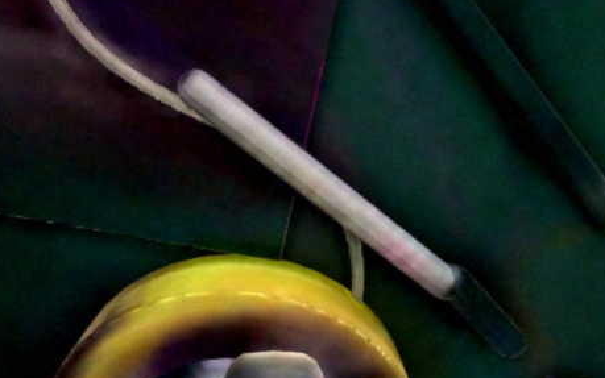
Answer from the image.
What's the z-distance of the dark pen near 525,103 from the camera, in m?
0.11 meters
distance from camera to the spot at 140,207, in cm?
12 centimeters
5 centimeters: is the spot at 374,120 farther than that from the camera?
Yes
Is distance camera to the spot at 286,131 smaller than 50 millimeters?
No
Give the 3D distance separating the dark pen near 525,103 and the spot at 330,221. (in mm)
53 millimeters
